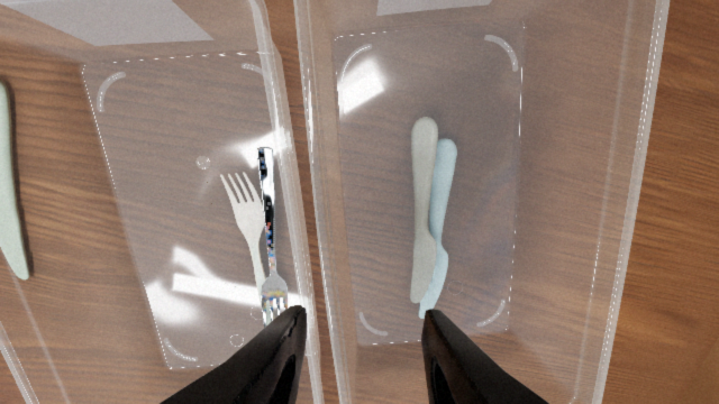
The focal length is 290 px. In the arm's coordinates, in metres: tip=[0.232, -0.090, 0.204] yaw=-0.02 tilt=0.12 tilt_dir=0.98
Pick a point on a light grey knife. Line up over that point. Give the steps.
Light grey knife: pixel (424, 266)
Going straight down, the gripper lands at: (352, 199)
Error right in the image: about 0.066 m
Error up in the image: about -0.060 m
Image right, in the arm's axes = (cos(yaw), sin(yaw)) = (cos(-0.02), sin(-0.02)) = (1.000, -0.020)
Image up, in the arm's axes = (-sin(yaw), cos(yaw)) = (0.020, 1.000)
Move = error right * image right + error up * image up = 0.066 * (1.000, -0.020) + (-0.060) * (0.020, 1.000) = (0.065, -0.061) m
Target = tip + move = (0.232, -0.090) + (0.065, -0.061) = (0.297, -0.151) m
Distance to move = sqrt(0.065^2 + (-0.061)^2) = 0.089 m
Lined up already (within 0.02 m)? 0.089 >= 0.02, so no
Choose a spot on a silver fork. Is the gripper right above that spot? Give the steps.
Silver fork: pixel (266, 171)
Going straight down, the gripper lands at: (352, 199)
Error right in the image: about -0.072 m
Error up in the image: about 0.026 m
Image right, in the arm's axes = (cos(yaw), sin(yaw)) = (cos(-0.02), sin(-0.02)) = (1.000, -0.020)
Image up, in the arm's axes = (-sin(yaw), cos(yaw)) = (0.020, 1.000)
Move = error right * image right + error up * image up = -0.072 * (1.000, -0.020) + 0.026 * (0.020, 1.000) = (-0.071, 0.027) m
Target = tip + move = (0.232, -0.090) + (-0.071, 0.027) = (0.161, -0.063) m
Distance to move = sqrt((-0.071)^2 + 0.027^2) = 0.076 m
Lined up (within 0.02 m)? 0.076 >= 0.02, so no
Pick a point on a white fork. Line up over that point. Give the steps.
White fork: pixel (253, 229)
Going straight down, the gripper lands at: (352, 199)
Error right in the image: about -0.087 m
Error up in the image: about -0.027 m
Image right, in the arm's axes = (cos(yaw), sin(yaw)) = (cos(-0.02), sin(-0.02)) = (1.000, -0.020)
Image up, in the arm's axes = (-sin(yaw), cos(yaw)) = (0.020, 1.000)
Move = error right * image right + error up * image up = -0.087 * (1.000, -0.020) + (-0.027) * (0.020, 1.000) = (-0.088, -0.025) m
Target = tip + move = (0.232, -0.090) + (-0.088, -0.025) = (0.144, -0.115) m
Distance to move = sqrt((-0.088)^2 + (-0.025)^2) = 0.091 m
Lined up already (within 0.02 m)? 0.091 >= 0.02, so no
